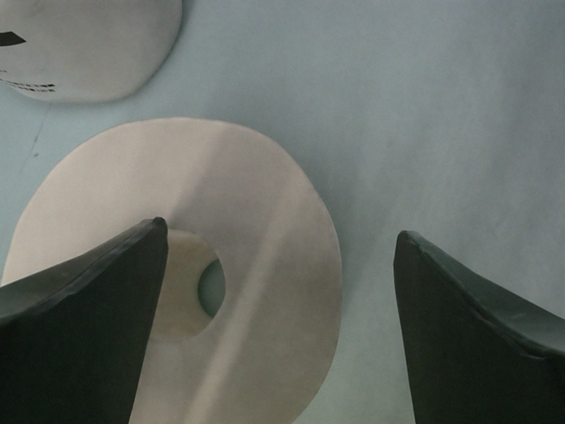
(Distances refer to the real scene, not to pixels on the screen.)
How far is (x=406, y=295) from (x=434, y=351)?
0.026 metres

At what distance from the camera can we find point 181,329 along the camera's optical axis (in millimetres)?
190

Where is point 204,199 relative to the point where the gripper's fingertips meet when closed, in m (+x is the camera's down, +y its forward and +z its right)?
(-0.007, 0.018, -0.024)

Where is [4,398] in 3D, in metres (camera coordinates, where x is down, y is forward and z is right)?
(0.026, 0.071, -0.038)

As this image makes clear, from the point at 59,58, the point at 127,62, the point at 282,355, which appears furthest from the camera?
the point at 127,62

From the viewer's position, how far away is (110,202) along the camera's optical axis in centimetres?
16.8

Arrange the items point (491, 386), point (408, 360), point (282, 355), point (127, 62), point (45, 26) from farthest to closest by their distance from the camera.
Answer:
point (127, 62)
point (45, 26)
point (282, 355)
point (408, 360)
point (491, 386)

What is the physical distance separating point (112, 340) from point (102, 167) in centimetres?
7.5

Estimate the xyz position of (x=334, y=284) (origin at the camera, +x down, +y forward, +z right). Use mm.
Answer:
(22, 157, 16)

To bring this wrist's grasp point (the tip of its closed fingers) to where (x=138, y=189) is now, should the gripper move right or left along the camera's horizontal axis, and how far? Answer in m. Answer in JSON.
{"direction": "left", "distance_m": 0.046}

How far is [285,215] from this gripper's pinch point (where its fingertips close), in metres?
0.015

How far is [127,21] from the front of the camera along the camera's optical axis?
235 mm

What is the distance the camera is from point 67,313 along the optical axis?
0.289ft

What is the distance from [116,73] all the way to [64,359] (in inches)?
7.80

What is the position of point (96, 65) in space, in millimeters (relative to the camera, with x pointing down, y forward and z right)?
(-69, 243, -87)

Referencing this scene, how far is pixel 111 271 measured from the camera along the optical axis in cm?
10.7

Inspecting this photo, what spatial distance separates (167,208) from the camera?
0.545ft

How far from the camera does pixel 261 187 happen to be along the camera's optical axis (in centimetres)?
16.4

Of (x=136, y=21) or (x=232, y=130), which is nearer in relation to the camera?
(x=232, y=130)

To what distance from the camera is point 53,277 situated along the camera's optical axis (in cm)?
9.8

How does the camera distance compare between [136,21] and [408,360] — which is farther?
[136,21]

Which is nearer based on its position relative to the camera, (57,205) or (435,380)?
(435,380)

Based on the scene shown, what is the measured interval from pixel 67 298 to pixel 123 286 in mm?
28

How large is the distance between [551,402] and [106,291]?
81 mm

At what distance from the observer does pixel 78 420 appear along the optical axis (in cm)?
9.6

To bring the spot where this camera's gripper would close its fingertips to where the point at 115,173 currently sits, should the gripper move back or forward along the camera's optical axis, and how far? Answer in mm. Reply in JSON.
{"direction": "forward", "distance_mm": 23}

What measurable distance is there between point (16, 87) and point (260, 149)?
16.3cm
